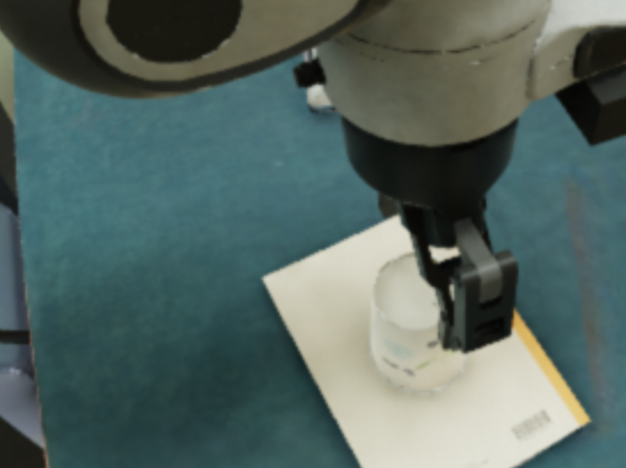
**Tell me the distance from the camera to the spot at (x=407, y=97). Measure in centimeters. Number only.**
24.3

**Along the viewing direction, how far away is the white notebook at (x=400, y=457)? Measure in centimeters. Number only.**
46.8

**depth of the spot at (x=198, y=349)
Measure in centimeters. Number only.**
53.6

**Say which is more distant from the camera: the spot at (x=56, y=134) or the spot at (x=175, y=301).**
spot at (x=56, y=134)

